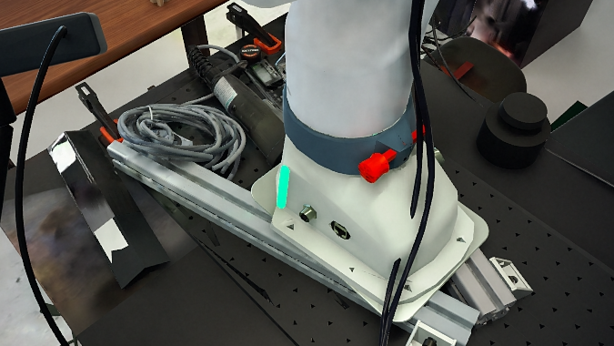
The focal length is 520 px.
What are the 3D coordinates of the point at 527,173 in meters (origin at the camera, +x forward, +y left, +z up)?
(0.667, -0.280, -0.001)

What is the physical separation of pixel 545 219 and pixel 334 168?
1.028 ft

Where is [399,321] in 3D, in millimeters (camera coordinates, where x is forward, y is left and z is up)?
(490, -87, -140)

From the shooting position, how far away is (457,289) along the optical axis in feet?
1.773

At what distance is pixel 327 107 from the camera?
419mm

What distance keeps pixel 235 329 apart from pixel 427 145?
277 mm

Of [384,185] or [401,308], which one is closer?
[384,185]

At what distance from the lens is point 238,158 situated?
66.1cm

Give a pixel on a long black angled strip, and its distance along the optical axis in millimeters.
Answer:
[96,179], 641 millimeters

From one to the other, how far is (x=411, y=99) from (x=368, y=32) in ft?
0.370

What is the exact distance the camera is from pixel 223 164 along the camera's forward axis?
0.619m

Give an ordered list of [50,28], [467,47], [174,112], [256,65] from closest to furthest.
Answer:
[50,28], [174,112], [256,65], [467,47]

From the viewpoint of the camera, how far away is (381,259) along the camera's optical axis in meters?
0.487

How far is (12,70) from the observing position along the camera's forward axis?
14.09 inches

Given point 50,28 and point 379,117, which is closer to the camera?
point 50,28

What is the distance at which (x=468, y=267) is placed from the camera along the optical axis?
1.780 ft

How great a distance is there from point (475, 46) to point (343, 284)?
136.0 centimetres

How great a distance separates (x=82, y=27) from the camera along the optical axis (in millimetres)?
360

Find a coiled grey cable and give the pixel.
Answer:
[226, 127]
